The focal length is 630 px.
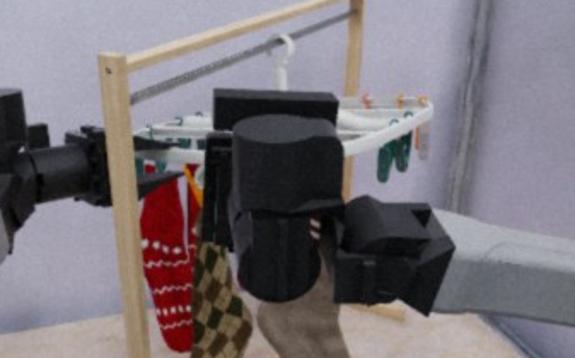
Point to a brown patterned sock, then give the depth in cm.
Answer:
(212, 300), 71.6 cm

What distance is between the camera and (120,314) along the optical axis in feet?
3.93

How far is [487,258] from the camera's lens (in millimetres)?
428

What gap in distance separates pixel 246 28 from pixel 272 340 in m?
0.36

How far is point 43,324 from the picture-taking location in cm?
117.4

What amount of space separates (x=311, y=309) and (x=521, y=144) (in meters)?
0.65

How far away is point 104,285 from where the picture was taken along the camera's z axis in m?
1.19

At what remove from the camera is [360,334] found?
1166 millimetres

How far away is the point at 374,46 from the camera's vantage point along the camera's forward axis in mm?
1192

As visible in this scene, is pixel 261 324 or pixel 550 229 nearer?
pixel 261 324

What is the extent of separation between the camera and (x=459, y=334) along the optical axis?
117.7 cm

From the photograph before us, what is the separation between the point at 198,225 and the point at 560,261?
1.131 feet

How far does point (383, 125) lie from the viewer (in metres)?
0.76

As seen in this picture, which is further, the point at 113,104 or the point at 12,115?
the point at 12,115

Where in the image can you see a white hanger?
(360, 135)

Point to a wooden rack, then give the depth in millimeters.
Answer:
(120, 166), 565 millimeters

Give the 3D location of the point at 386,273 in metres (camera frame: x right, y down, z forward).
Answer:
(0.063, 0.062, 0.413)

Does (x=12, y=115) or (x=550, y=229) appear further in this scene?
(x=550, y=229)

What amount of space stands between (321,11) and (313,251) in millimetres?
787

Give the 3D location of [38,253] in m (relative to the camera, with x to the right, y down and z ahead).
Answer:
(-0.462, 0.137, 1.117)
